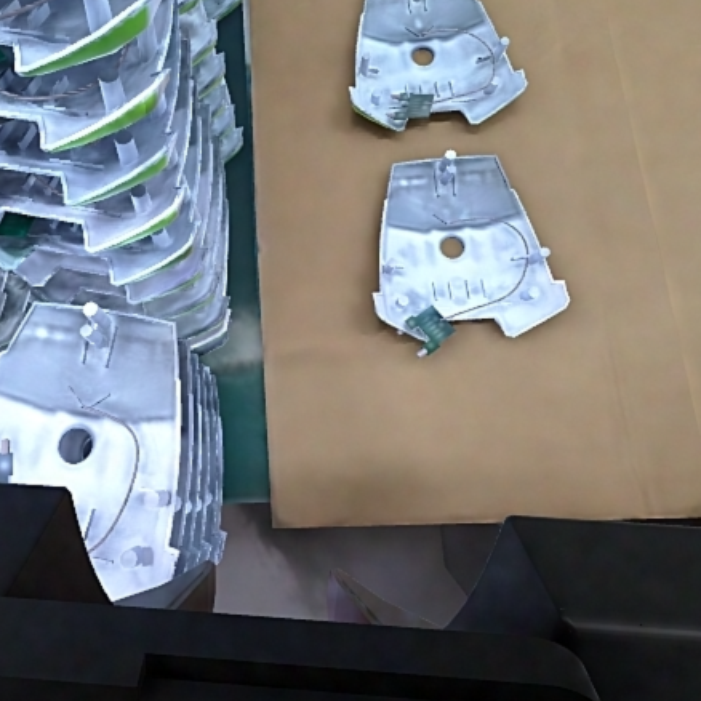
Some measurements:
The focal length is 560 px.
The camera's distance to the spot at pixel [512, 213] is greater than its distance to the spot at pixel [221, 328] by 0.051 metres.
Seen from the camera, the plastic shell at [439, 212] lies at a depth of 0.351 metres.
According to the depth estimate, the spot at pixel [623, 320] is 0.358 metres from the camera.
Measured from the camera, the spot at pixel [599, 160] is 0.365 metres away.
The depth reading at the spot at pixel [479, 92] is 0.354 metres.
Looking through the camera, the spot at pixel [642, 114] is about 0.369 metres away.
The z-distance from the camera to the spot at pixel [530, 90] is 0.365 metres.
